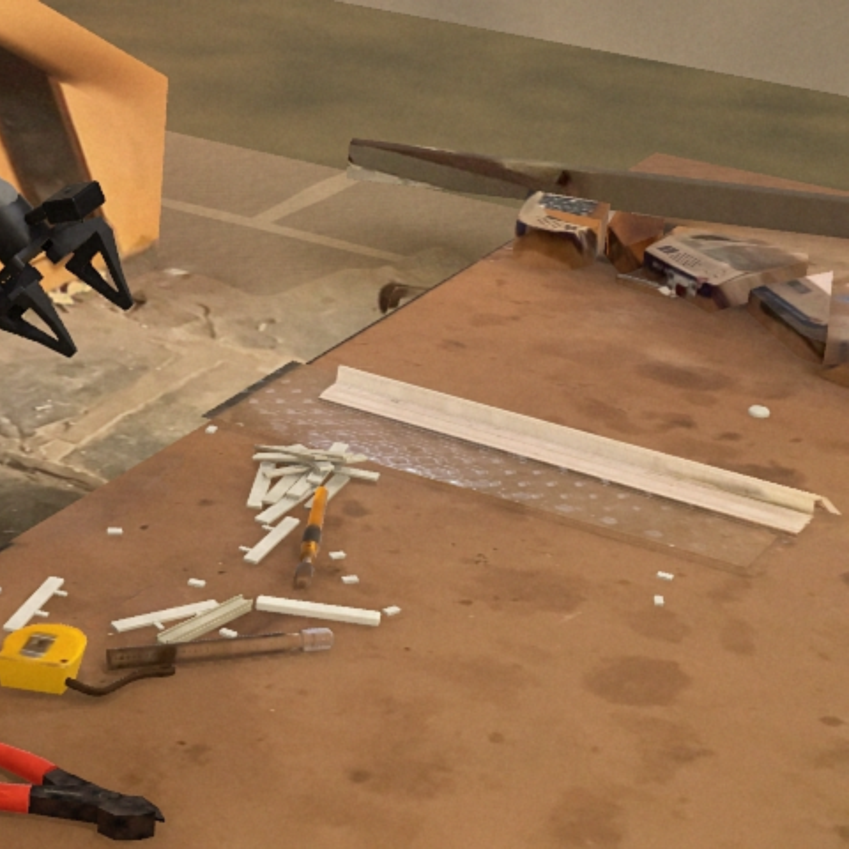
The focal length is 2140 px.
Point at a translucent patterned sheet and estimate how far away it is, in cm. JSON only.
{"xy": [648, 520], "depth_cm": 176.3}
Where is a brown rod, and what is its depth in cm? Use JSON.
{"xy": [290, 642], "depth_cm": 151.9}
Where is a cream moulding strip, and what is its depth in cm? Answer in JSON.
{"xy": [671, 480], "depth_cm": 182.8}
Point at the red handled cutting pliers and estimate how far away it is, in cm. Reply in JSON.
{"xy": [112, 809], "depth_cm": 129.7}
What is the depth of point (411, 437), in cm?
188.8
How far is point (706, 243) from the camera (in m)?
2.390
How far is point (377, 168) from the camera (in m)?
2.613
